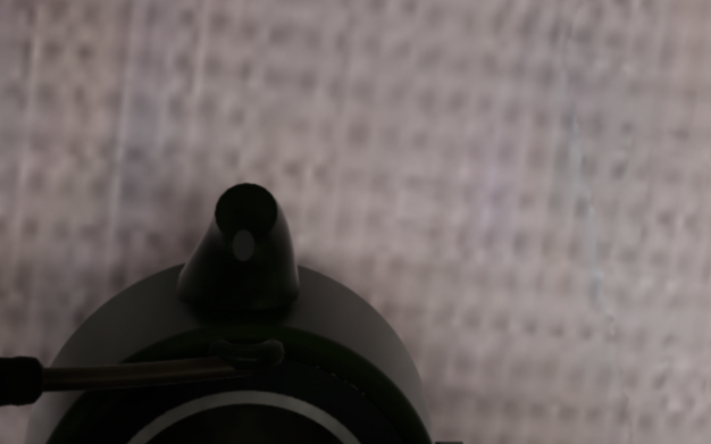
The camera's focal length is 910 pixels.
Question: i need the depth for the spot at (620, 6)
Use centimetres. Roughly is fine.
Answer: Its depth is about 25cm.

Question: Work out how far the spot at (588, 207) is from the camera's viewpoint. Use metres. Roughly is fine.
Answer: Roughly 0.25m from the viewpoint.

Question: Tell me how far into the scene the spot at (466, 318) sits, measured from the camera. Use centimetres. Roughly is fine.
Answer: That's 26cm.

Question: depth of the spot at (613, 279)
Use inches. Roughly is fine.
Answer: It's roughly 10in from the lens.

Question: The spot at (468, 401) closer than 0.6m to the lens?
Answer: Yes.

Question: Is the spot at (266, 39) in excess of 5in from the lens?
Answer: Yes.

